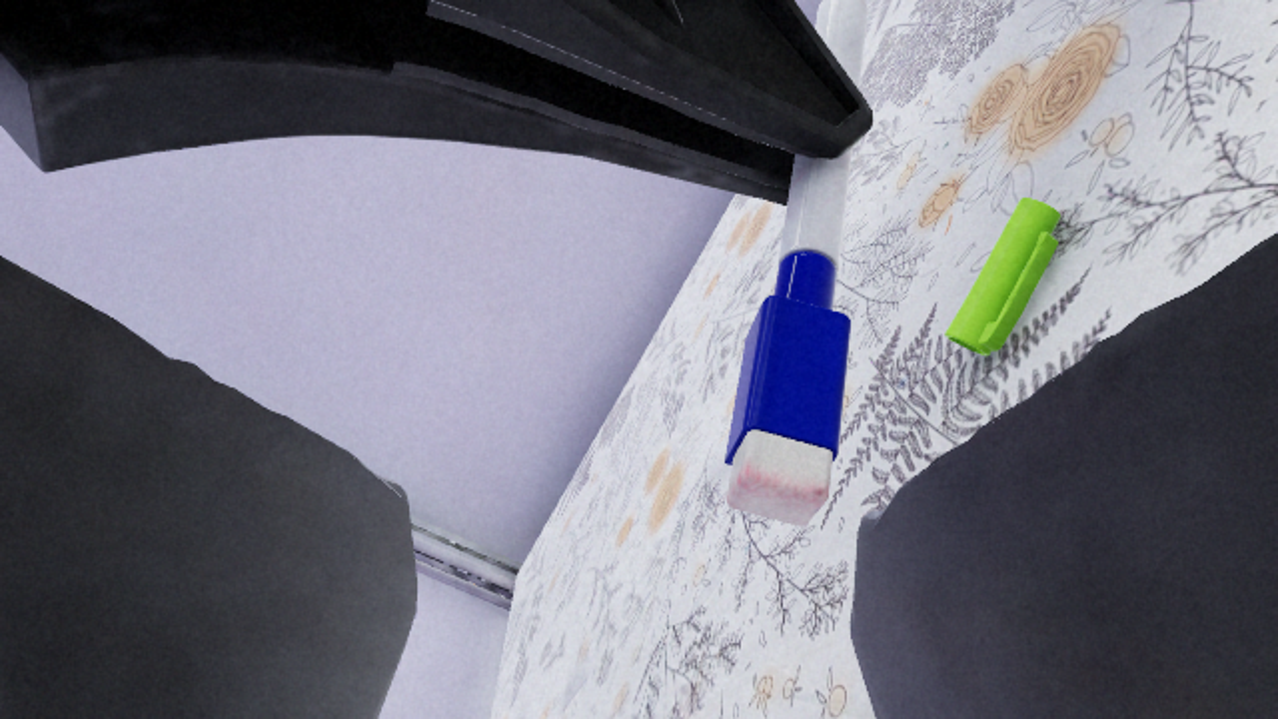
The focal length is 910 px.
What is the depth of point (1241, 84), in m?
0.200
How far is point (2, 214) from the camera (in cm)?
68.1
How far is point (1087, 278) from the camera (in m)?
0.219
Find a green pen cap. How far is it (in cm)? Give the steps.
Pixel: (999, 300)
Opposite edges: (969, 349), (1049, 205)
Apparent size = sqrt((1049 - 969)^2 + (349 - 205)^2) = 165 px
Actual size: about 4.2 cm
Distance = focal length * actual size / apparent size = 910 * 4.2 / 165 = 23.2 cm
